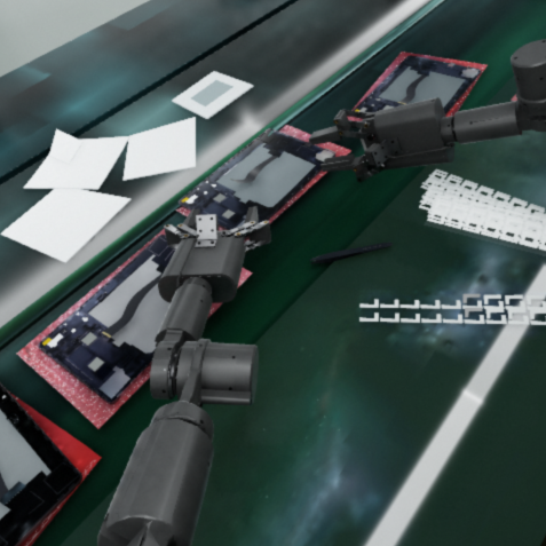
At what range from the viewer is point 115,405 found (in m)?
0.734

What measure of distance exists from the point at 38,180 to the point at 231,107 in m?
0.407

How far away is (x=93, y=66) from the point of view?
135.0 centimetres

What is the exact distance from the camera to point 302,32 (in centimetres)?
130.5

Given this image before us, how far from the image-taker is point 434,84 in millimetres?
1064

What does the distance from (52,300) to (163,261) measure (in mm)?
173

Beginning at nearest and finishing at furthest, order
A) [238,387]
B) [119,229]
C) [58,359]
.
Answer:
[238,387] → [58,359] → [119,229]

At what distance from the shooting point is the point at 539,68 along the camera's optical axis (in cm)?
60.1

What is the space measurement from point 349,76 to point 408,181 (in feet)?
1.202

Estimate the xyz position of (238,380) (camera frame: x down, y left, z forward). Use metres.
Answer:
(0.102, 0.032, 0.550)

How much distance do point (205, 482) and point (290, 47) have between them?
107.4 centimetres

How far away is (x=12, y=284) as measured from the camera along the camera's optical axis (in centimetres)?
90.7

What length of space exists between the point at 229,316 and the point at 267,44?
80.0 centimetres

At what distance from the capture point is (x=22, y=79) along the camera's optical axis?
136.5cm

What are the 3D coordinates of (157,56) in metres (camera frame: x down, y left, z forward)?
(-0.540, 0.288, 1.332)

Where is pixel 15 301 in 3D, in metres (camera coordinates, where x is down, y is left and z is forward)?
(0.040, 0.394, 0.882)

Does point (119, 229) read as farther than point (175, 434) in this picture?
Yes

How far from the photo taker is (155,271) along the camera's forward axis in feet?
2.838

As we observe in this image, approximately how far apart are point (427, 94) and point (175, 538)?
0.914 meters

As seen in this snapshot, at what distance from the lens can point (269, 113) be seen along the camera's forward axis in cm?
109.8

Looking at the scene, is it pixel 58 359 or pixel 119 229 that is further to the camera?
pixel 119 229

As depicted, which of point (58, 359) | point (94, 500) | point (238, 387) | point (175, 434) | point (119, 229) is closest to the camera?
point (175, 434)

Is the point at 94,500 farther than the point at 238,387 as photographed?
Yes
